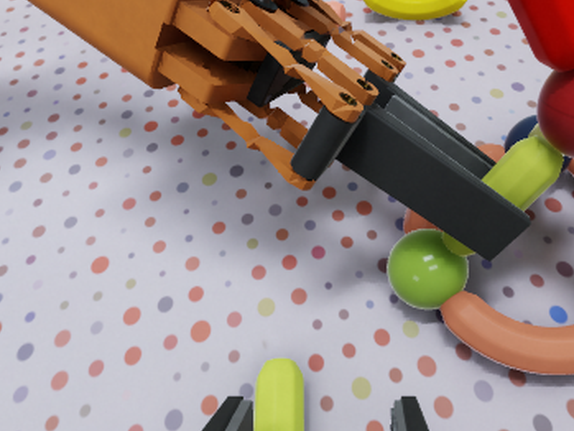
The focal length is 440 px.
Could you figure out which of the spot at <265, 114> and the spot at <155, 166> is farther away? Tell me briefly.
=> The spot at <155, 166>, by depth.
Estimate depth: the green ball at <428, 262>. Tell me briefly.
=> Maybe 6.5 in.
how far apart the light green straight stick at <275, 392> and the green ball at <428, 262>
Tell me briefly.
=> My estimate is 3.0 in.
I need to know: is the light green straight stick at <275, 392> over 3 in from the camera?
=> yes
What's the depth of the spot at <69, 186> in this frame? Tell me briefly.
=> The camera is 10.9 in from the spot at <69, 186>.
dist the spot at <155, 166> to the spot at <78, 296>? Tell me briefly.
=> Straight line: 3.3 in.
